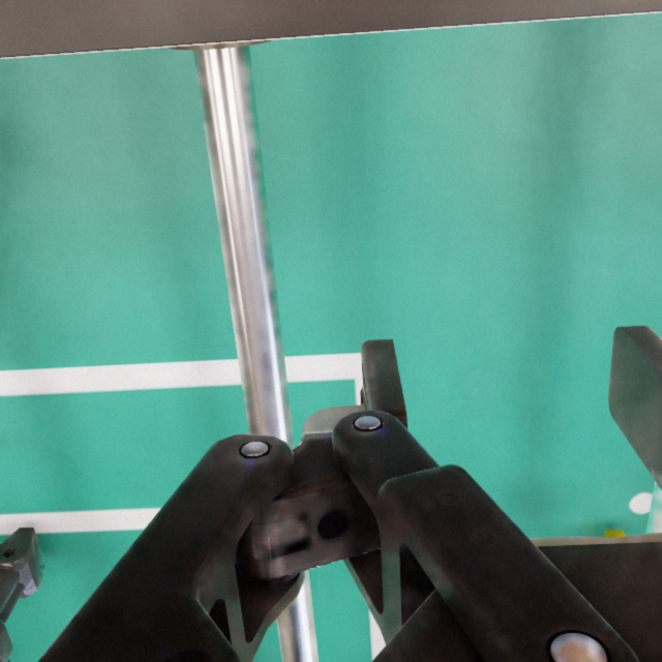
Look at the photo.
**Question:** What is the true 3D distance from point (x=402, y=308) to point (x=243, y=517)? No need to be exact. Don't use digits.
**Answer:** nine inches

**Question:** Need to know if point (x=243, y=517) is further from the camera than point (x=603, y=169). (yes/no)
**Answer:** no

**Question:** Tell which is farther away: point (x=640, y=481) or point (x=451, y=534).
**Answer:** point (x=640, y=481)

